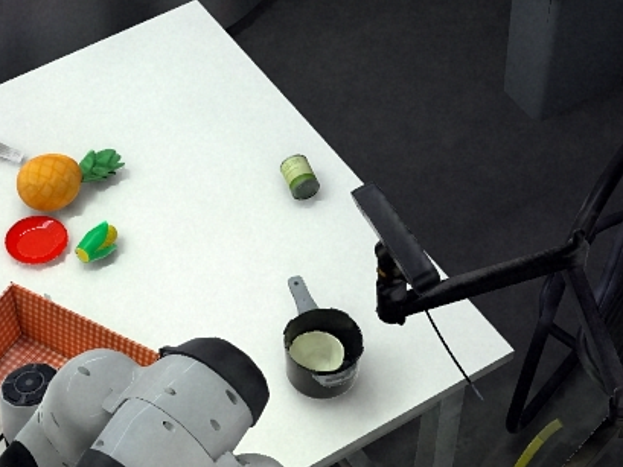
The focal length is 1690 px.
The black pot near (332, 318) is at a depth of 2.48 meters.
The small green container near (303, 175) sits 2.68 meters from the camera.
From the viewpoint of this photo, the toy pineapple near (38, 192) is 2.63 meters away.
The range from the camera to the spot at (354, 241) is 2.65 meters.
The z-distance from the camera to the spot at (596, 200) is 2.88 meters.
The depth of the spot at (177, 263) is 2.62 meters.
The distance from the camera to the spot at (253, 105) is 2.84 meters.
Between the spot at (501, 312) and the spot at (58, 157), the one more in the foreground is the spot at (58, 157).
